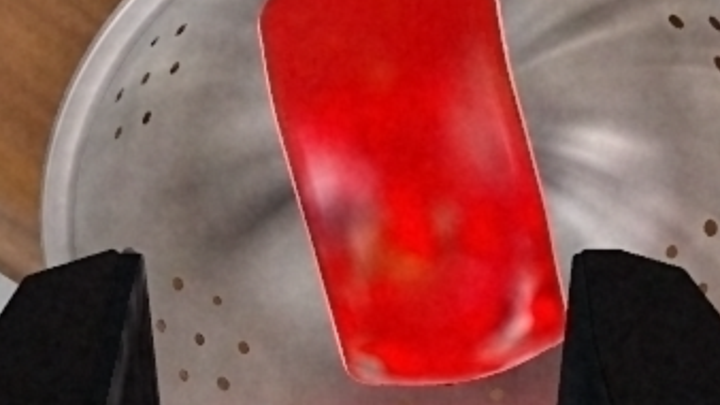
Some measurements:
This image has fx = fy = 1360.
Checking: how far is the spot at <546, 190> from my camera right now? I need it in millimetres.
192
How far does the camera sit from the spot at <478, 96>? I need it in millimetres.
151
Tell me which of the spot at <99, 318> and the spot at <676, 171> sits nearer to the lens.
spot at <99, 318>
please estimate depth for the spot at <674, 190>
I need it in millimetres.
185
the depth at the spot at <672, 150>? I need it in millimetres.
183
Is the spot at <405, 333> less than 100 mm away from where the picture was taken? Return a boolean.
False
